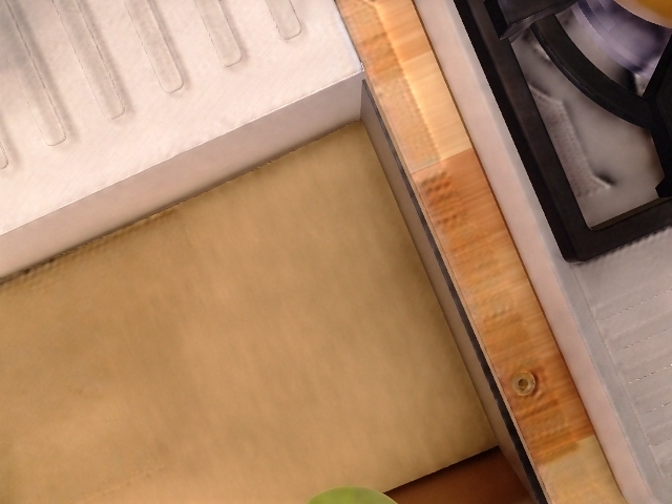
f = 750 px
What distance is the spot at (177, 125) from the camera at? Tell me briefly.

The estimated depth of the spot at (177, 125) from the camera is 213 mm.

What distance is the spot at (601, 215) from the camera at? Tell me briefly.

The estimated depth of the spot at (601, 215) from the camera is 200 mm.

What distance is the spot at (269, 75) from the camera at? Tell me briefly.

The estimated depth of the spot at (269, 75) from the camera is 212 mm.

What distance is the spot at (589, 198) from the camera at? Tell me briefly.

The estimated depth of the spot at (589, 198) from the camera is 200 mm.

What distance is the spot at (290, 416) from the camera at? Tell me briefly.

The estimated depth of the spot at (290, 416) from the camera is 308 mm.

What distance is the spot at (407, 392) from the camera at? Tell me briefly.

The estimated depth of the spot at (407, 392) from the camera is 305 mm.

